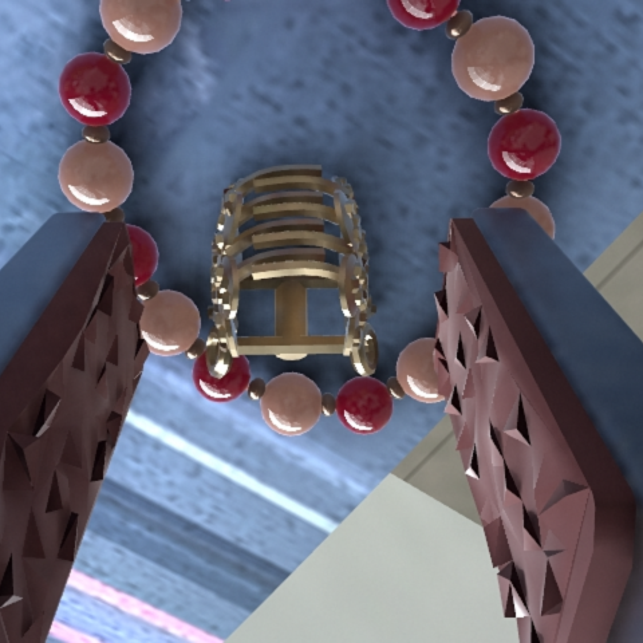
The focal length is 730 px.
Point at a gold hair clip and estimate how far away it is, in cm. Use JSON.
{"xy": [290, 302], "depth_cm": 8.7}
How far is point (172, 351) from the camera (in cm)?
8.9
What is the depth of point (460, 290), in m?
0.063
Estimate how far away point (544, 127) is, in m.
0.076
